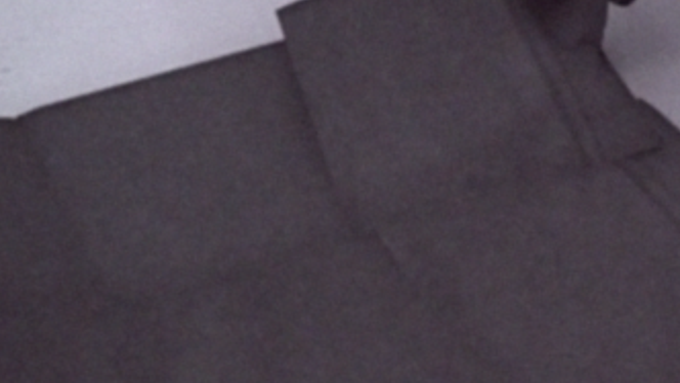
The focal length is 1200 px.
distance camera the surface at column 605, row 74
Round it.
28 cm
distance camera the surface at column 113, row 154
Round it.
28 cm
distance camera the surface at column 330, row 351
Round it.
24 cm
